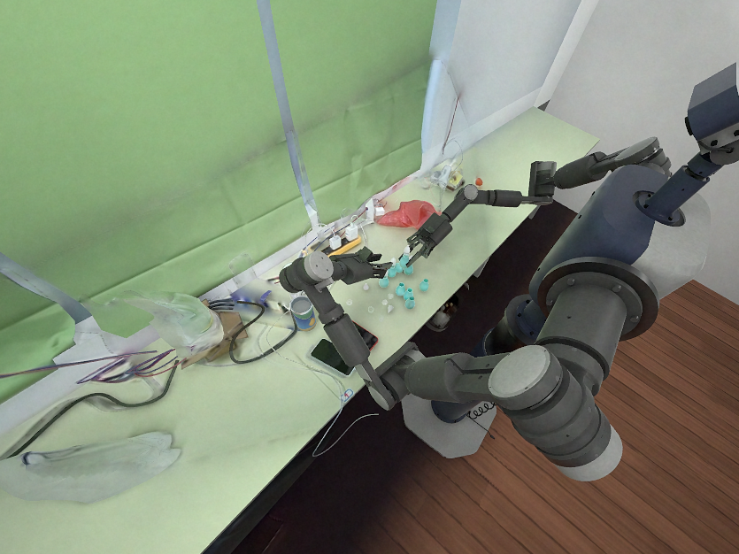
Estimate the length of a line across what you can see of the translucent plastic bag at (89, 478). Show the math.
Physical span ≈ 13.2 cm
Edge pixels: (84, 444), (93, 502)
Apparent span = √((93 - 84)² + (502 - 444)²) = 59 px
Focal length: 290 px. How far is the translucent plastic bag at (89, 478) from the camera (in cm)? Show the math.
Distance = focal length × physical span / apparent span = 290 × 13.2 / 59 = 64.9 cm
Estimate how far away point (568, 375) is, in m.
0.347
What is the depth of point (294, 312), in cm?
84.8
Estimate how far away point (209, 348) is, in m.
0.830
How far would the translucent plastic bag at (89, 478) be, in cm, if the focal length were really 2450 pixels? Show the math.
Distance = focal length × physical span / apparent span = 2450 × 13.2 / 59 = 548.1 cm
